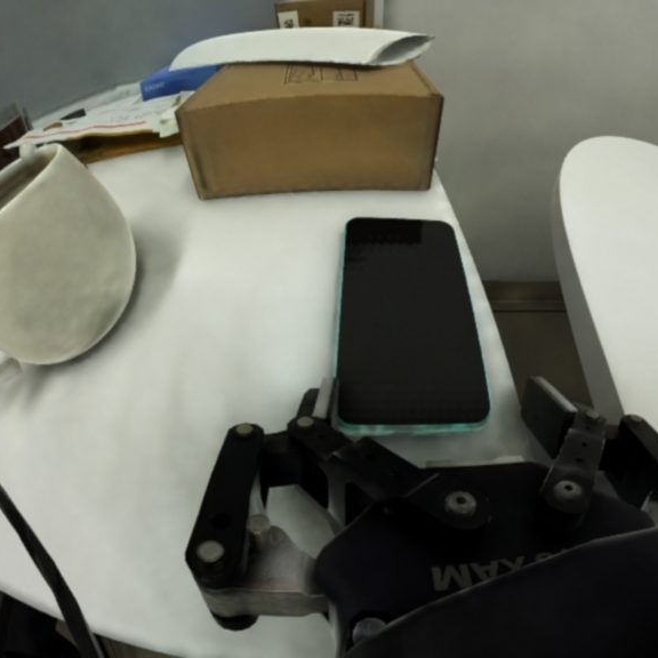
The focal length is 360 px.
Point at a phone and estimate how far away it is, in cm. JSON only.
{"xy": [435, 351], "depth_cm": 16.2}
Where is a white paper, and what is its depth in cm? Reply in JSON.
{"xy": [249, 49], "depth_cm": 25.9}
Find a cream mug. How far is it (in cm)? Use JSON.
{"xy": [63, 253], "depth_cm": 12.4}
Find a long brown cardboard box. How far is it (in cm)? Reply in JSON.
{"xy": [283, 130], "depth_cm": 21.2}
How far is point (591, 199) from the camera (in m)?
0.269
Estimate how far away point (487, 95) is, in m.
0.598
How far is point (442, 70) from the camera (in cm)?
55.9
